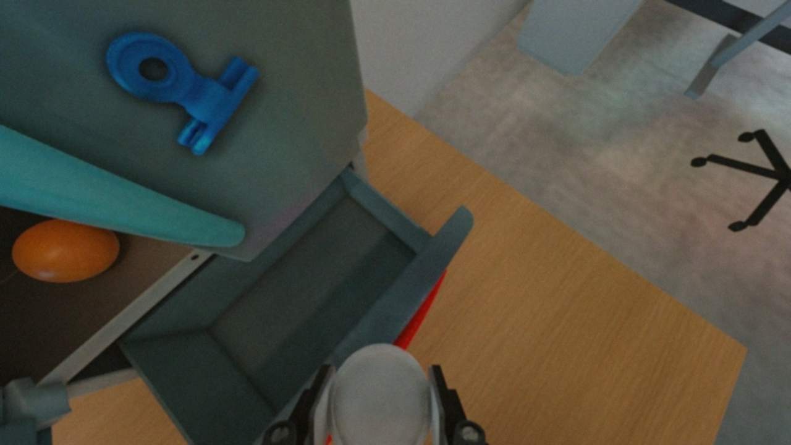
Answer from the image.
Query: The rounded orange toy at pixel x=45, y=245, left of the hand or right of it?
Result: Left.
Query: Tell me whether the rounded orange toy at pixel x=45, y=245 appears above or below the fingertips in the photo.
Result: Above.
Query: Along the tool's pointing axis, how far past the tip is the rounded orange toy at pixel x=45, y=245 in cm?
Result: 2.1 centimetres.
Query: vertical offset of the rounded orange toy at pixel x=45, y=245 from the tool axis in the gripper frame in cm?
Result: 8.4 centimetres up.
